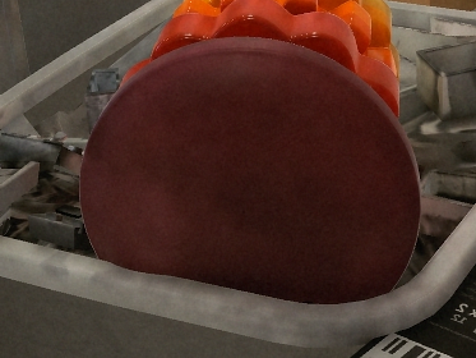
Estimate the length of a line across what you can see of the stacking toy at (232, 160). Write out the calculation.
True size ≈ 14.8 cm
Endpoints: (90, 133), (420, 197)
Apparent size = √((420 - 90)² + (197 - 133)²) = 336 px
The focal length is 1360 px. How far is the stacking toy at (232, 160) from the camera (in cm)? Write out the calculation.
Distance from the camera = focal length · true size / apparent size = 1360 · 14.8 / 336 = 59.9 cm
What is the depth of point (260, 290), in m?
0.608
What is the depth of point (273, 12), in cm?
62.3
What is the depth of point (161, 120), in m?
0.582
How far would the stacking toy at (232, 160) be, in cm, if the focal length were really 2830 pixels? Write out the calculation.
Distance from the camera = focal length · true size / apparent size = 2830 · 14.8 / 336 = 124.7 cm
